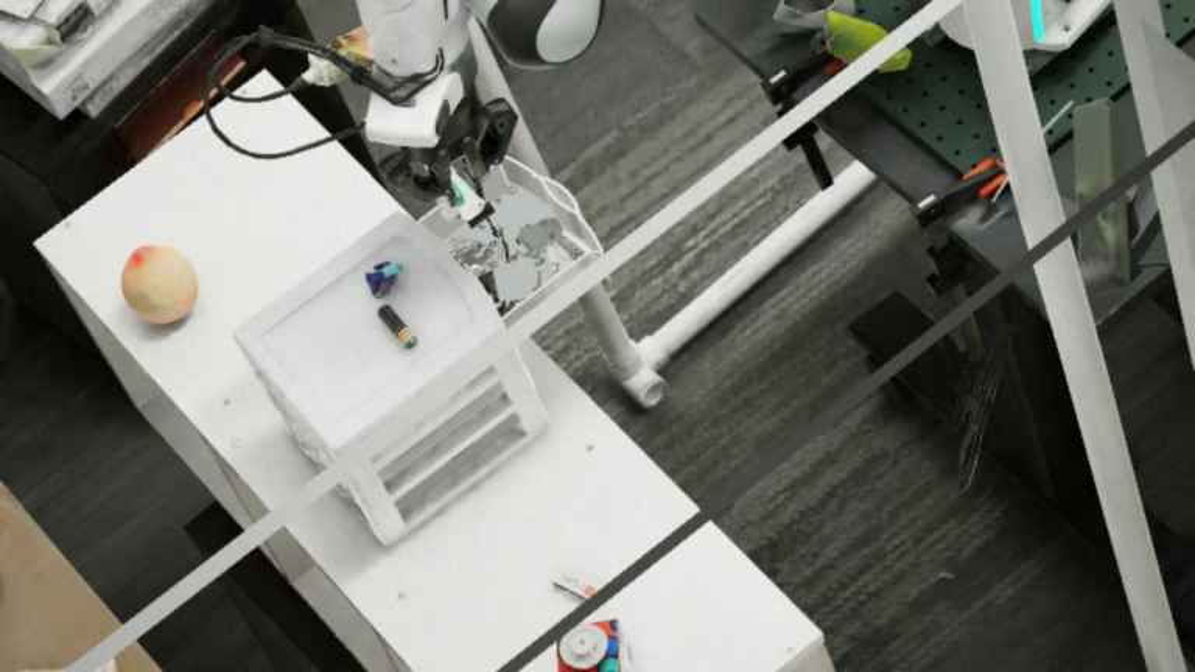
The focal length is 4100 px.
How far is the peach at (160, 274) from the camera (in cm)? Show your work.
Actual size ≈ 7.7 cm
Opposite edges: (160, 244), (160, 323)
Size in the image = 323 − 244 = 79 px
Depth = focal length × actual size ÷ size in the image = 4100 × 7.7 ÷ 79 = 399.6 cm
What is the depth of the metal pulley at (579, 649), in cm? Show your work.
Actual size ≈ 4.5 cm
Opposite edges: (566, 663), (602, 628)
Size in the image = √((602 − 566)² + (663 − 628)²) = 50 px
Depth = focal length × actual size ÷ size in the image = 4100 × 4.5 ÷ 50 = 369.0 cm
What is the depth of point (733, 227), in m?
4.960
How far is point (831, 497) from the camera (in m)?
4.718
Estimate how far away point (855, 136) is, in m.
4.003
